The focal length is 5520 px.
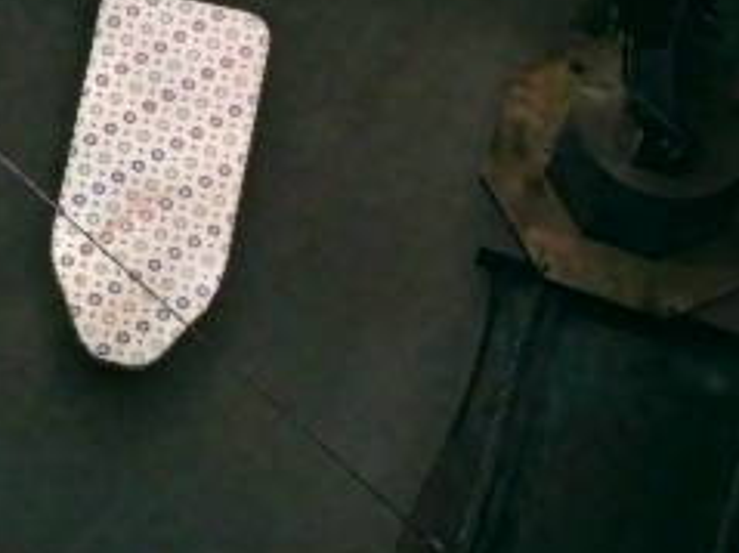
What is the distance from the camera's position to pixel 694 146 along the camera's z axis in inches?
138.92

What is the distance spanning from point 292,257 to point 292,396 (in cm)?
10.3

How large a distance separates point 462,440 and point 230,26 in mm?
321

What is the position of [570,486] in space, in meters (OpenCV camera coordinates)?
(0.130, 0.136, 3.574)

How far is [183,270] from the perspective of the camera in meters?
3.560

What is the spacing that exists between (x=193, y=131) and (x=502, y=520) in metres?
0.328

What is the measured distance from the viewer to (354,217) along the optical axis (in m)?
3.642

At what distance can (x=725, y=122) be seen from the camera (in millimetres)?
3593

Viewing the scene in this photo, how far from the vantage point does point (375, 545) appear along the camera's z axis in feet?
11.571

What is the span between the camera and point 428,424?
11.730 ft

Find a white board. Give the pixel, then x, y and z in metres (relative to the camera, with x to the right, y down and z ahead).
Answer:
(153, 183), at (-0.141, -0.060, 3.586)

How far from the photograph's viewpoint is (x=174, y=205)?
3.582 m

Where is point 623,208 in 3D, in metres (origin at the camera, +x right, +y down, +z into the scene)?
(0.164, -0.044, 3.576)

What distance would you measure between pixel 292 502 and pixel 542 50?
0.394 m

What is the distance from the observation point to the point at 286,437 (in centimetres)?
355.4
